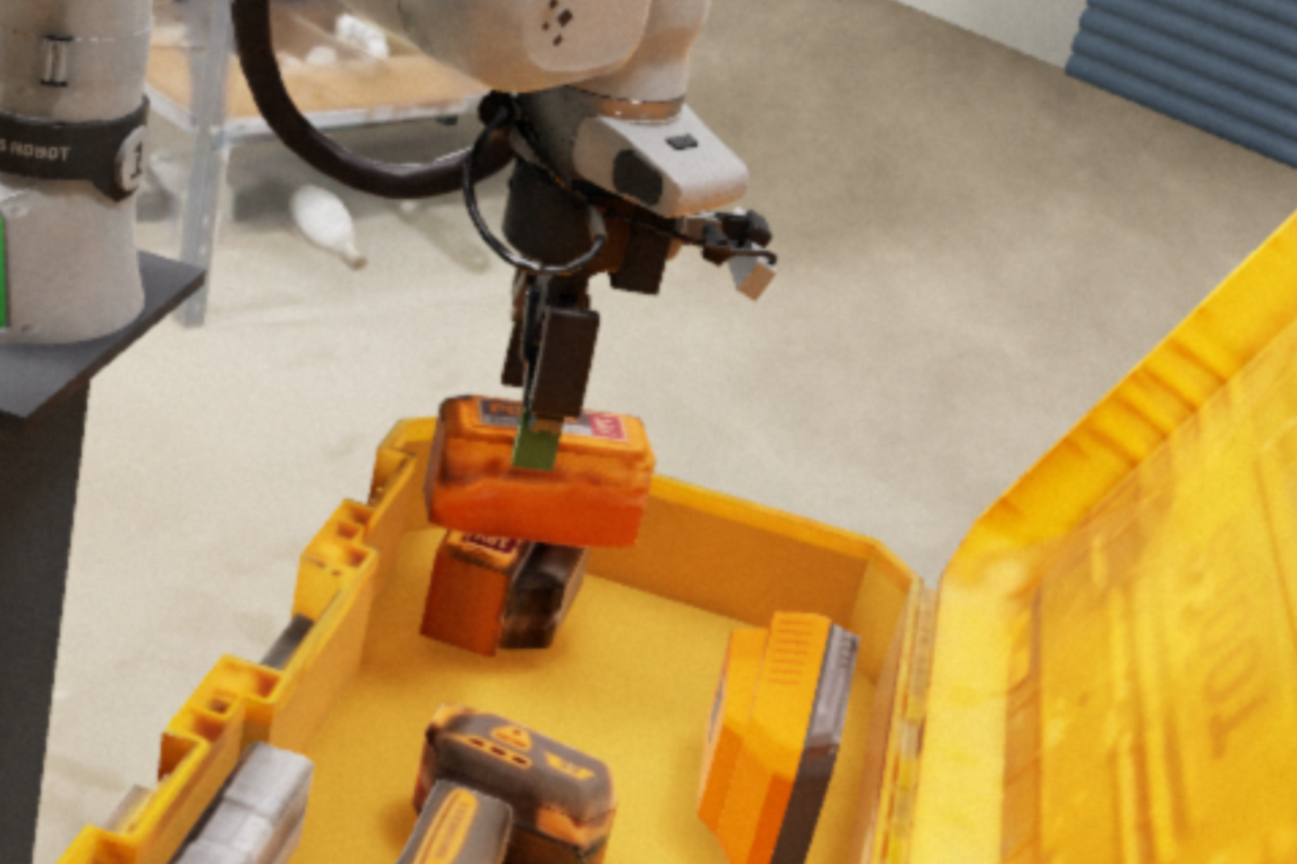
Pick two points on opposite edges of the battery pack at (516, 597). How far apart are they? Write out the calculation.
Actual size ≈ 8.3 cm
Endpoints: (430, 581), (568, 608)
Size in pixels = sqrt((568 - 430)^2 + (608 - 581)^2) = 141 px
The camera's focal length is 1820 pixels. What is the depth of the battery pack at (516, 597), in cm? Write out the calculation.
Depth = focal length * actual size / size in pixels = 1820 * 8.3 / 141 = 107.1 cm
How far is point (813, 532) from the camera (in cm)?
111.7
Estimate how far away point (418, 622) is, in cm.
107.3
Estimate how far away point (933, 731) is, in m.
0.933
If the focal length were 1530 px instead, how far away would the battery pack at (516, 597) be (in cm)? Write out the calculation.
Depth = focal length * actual size / size in pixels = 1530 * 8.3 / 141 = 90.1 cm
